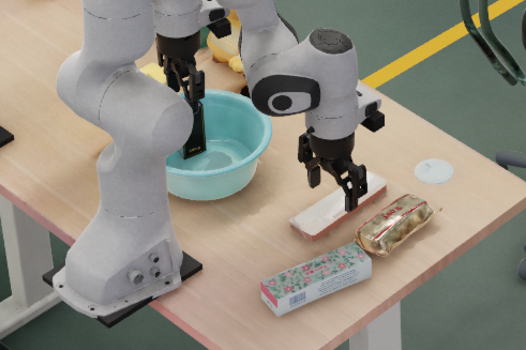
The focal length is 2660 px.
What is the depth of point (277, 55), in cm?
427.2
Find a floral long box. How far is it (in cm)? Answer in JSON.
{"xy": [289, 292], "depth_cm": 428.8}
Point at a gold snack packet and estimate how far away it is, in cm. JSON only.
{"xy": [397, 218], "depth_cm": 441.4}
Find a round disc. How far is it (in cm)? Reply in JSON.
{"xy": [436, 172], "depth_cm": 456.4}
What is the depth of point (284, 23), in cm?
434.4
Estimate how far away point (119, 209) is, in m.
4.28
